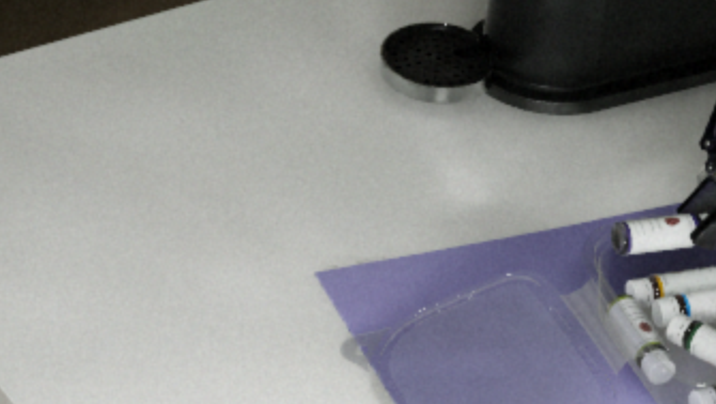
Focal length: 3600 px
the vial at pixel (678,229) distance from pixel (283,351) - 0.3 m
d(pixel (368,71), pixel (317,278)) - 0.3 m
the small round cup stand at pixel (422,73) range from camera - 2.8 m
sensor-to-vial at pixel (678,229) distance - 2.6 m
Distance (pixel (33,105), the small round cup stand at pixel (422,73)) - 0.3 m
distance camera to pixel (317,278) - 2.6 m
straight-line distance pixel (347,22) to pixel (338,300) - 0.4 m
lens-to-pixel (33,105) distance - 2.7 m
